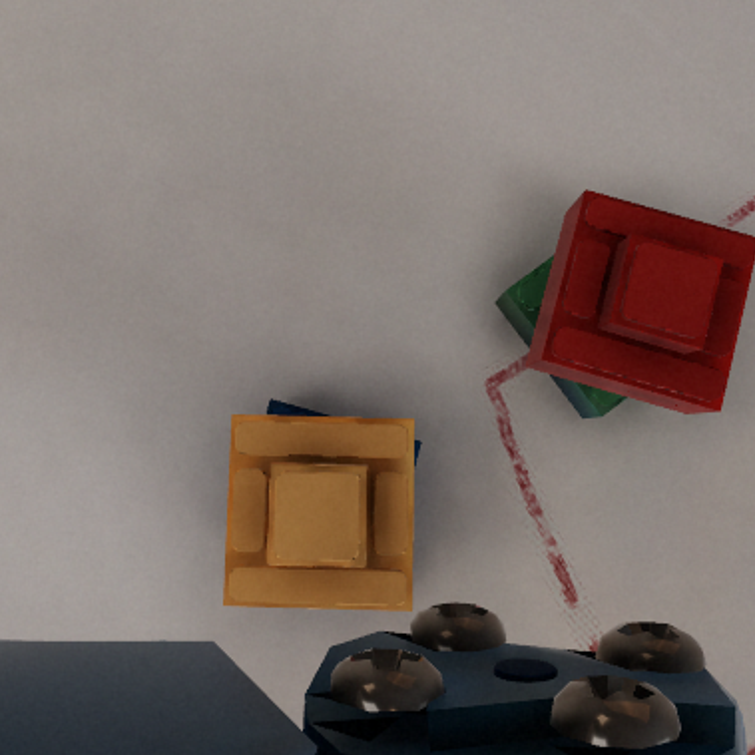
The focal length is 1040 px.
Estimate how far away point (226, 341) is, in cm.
23.3
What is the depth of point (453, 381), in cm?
23.0
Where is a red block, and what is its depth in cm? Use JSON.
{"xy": [616, 327], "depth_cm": 17.5}
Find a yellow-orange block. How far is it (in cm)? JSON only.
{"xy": [297, 538], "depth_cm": 16.5}
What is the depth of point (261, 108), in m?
0.243
